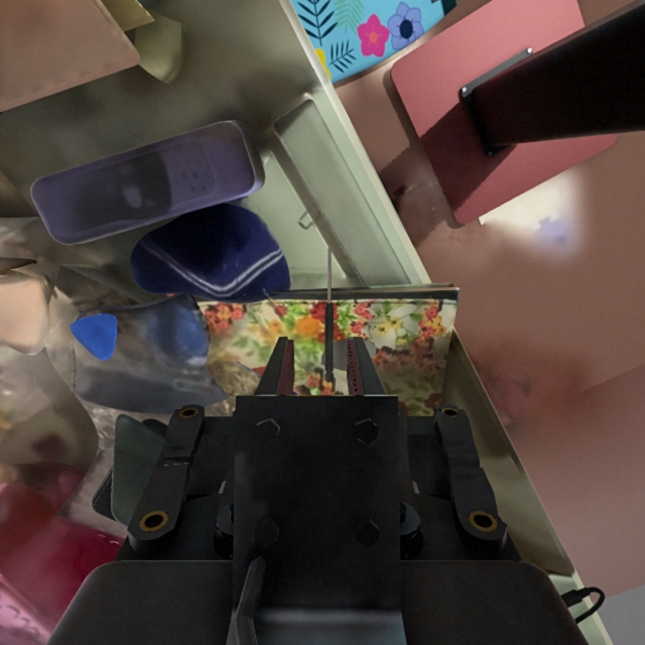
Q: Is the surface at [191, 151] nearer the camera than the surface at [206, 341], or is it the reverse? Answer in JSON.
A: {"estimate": "surface at [191, 151]"}
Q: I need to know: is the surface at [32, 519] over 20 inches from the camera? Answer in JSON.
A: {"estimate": false}
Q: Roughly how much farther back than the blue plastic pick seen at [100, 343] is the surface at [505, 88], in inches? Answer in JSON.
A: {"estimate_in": 27.4}
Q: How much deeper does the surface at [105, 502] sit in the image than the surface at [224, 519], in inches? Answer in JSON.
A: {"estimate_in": 6.2}
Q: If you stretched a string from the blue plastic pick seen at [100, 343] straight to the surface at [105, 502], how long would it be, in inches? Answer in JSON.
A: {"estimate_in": 3.8}
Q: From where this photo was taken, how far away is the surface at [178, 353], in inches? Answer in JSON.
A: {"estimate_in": 9.3}
